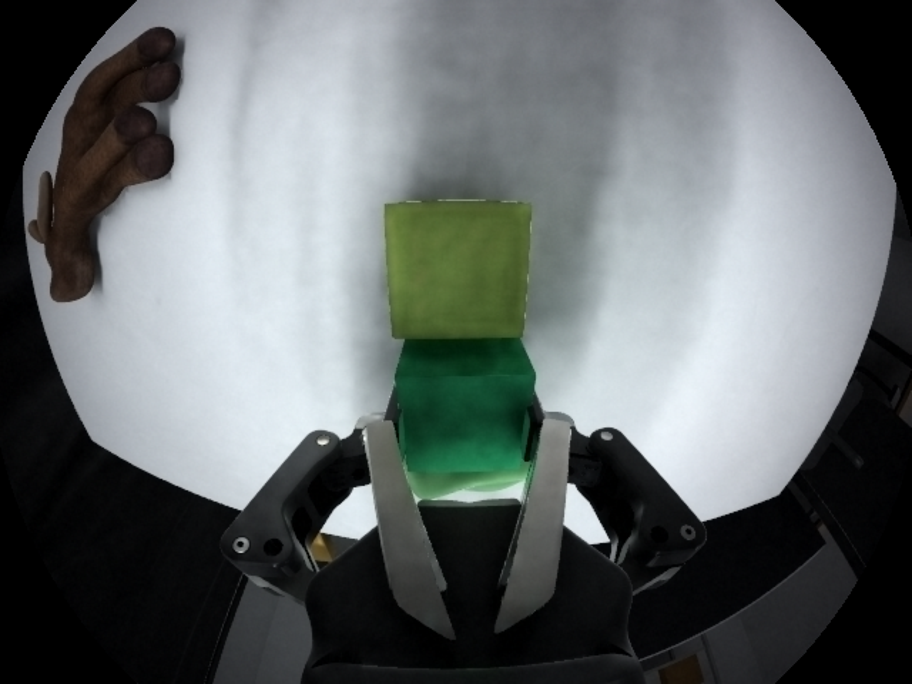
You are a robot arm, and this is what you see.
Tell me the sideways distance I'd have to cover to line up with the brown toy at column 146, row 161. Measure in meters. Something like 0.199 m to the left.
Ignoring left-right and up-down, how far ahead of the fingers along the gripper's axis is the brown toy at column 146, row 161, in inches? 0.7 in along the approach axis.
